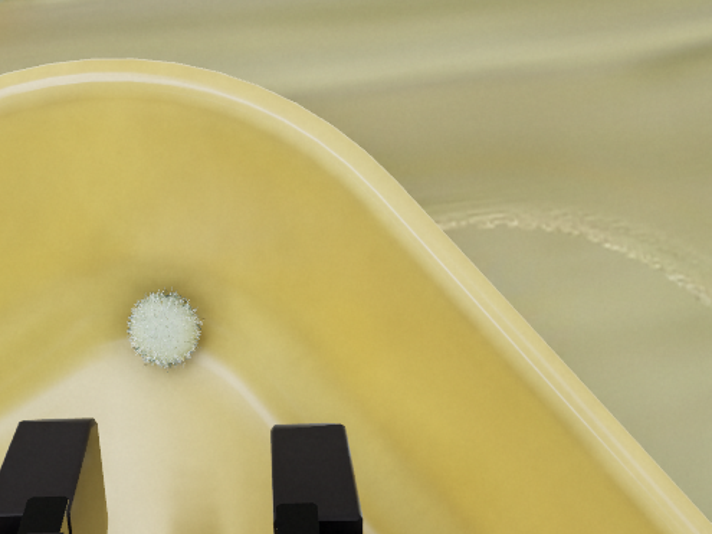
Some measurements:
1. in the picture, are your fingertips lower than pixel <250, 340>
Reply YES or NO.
YES
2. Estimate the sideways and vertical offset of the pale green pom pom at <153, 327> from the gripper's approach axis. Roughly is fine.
0.01 metres left, 0.02 metres down
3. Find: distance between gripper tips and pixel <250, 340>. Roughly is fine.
0.08 metres
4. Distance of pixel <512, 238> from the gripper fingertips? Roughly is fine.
0.12 metres
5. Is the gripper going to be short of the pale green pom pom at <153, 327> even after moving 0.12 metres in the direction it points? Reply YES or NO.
NO
